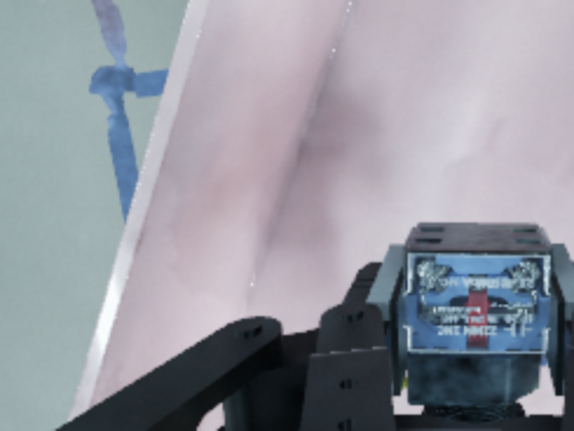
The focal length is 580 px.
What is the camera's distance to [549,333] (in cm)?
12.5

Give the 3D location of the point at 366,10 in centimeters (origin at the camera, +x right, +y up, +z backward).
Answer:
(3.0, 7.7, -21.2)

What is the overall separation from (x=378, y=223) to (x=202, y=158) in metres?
0.10

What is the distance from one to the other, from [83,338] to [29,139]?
89 millimetres

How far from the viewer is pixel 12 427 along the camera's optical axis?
324 millimetres

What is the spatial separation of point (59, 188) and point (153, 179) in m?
0.15

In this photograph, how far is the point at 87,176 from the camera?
0.895 ft

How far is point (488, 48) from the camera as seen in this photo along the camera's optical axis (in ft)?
0.66

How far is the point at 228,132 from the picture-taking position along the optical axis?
16.9 cm

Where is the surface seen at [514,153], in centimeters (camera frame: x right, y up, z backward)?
(8.7, 2.4, -20.9)

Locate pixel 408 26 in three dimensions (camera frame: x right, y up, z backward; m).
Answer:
(0.045, 0.070, -0.208)

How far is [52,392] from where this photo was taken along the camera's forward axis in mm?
312

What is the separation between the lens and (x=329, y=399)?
8.5 cm

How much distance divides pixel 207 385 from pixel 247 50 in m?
0.09

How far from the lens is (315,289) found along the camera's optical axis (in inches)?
9.98

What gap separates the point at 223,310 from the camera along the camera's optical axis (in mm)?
244
